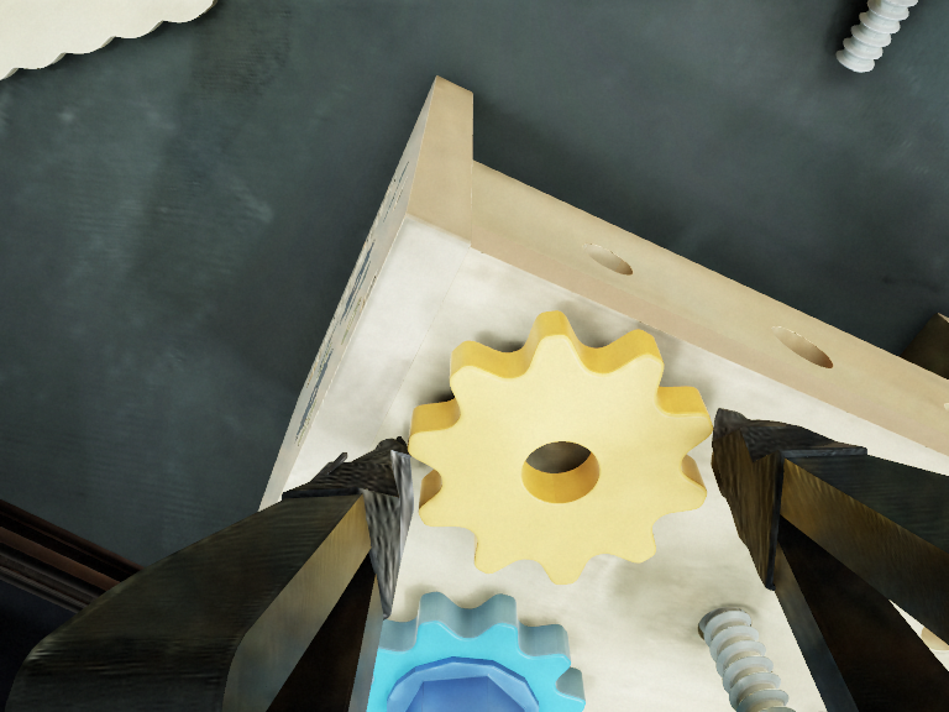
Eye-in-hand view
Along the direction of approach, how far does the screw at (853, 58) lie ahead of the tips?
125 millimeters

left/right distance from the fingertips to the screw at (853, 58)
94 millimeters to the right

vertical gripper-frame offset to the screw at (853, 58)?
45 millimeters up

